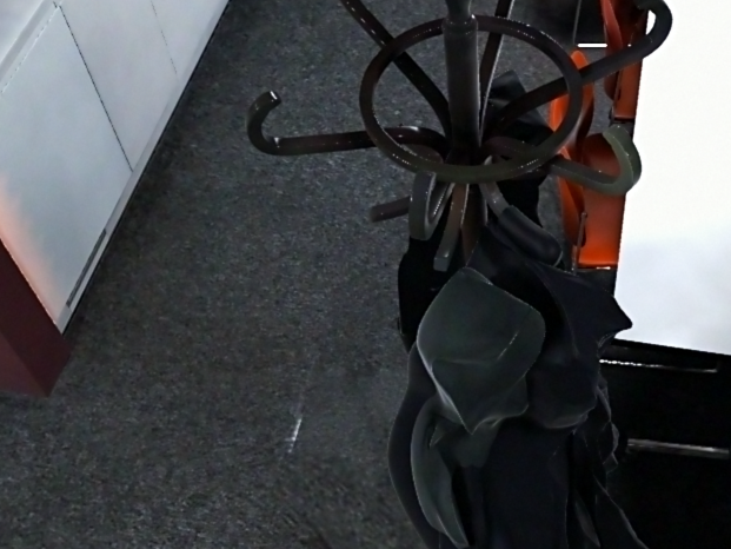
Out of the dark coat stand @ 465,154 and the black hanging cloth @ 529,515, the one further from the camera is the black hanging cloth.
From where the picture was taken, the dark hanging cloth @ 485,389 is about 134 centimetres away.
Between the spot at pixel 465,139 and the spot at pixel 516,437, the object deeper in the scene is the spot at pixel 516,437.
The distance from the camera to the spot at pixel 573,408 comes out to 133 centimetres.
